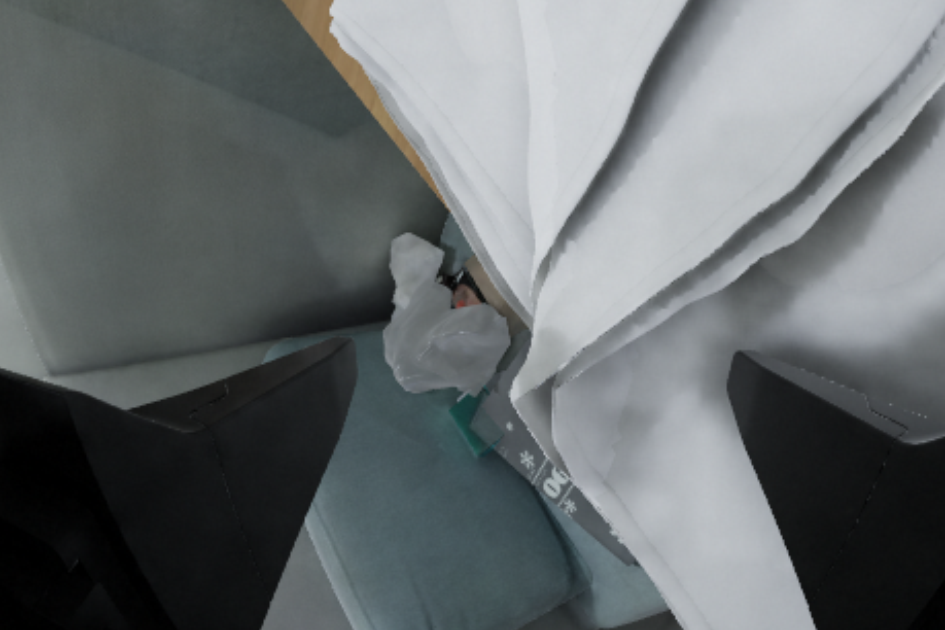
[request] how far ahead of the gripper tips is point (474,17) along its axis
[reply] 9.0 centimeters
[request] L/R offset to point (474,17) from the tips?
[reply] 2.3 centimeters to the left
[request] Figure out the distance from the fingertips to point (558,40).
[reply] 8.2 centimeters
